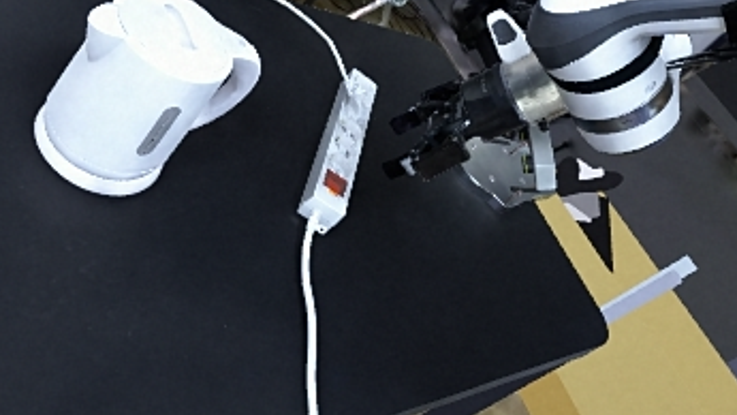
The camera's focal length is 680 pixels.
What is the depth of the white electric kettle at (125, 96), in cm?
65.7
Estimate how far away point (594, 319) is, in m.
1.148
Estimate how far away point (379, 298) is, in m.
0.845
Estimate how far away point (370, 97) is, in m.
1.067
